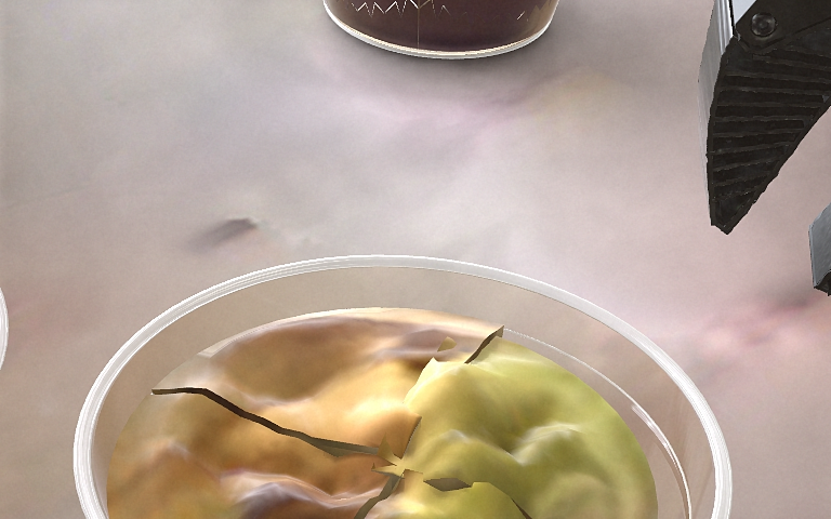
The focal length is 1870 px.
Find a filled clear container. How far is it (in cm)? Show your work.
Pixel: (418, 25)
Endpoints: (341, 29), (546, 29)
Size in the image = 546 - 341 = 205 px
Actual size ≈ 8.3 cm
Distance = focal length * actual size / size in the image = 1870 * 8.3 / 205 = 75.7 cm
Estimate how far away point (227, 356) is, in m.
0.454
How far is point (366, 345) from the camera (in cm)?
46.1
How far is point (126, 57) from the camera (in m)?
0.734
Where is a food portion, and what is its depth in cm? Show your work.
Pixel: (496, 410)
Endpoints: (405, 404), (644, 454)
Size in the image = sqrt((644 - 405)^2 + (454 - 404)^2) = 244 px
Actual size ≈ 5.7 cm
Distance = focal length * actual size / size in the image = 1870 * 5.7 / 244 = 43.7 cm
